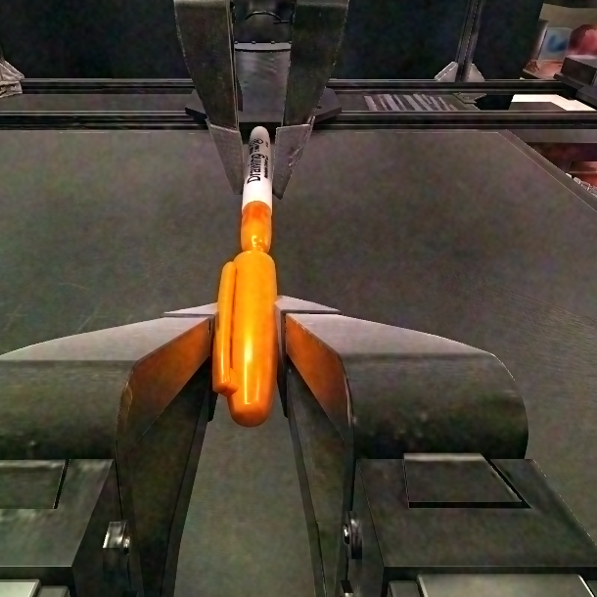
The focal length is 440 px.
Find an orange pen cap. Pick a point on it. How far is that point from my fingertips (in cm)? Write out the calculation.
Where the fingertips would meet: pixel (251, 319), depth ≈ 12.0 cm
Orange pen cap: pixel (243, 370), depth ≈ 9.3 cm
Forward = object depth - fingertip depth = 9.3 - 12.0 = -2.7 cm
Right of the fingertips ≈ -0.1 cm
Down from the fingertips ≈ 0.6 cm
Total distance = sqrt(forward^2 + right^2 + down^2) = sqrt((-2.7)^2 + (-0.1)^2 + 0.6^2) = 2.8 cm
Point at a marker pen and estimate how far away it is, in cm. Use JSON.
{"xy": [255, 185], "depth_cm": 17.9}
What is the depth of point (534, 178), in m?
0.46
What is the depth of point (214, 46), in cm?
16.8
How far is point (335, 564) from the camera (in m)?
0.07
